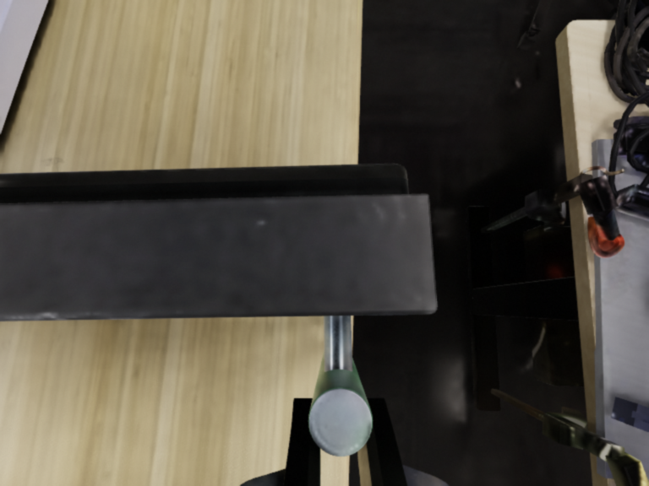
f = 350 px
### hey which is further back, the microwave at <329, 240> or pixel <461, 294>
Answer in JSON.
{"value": "pixel <461, 294>"}

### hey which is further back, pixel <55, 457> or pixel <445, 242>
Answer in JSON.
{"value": "pixel <445, 242>"}

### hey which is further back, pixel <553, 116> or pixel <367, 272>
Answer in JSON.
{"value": "pixel <553, 116>"}

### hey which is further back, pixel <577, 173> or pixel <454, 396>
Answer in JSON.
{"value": "pixel <454, 396>"}

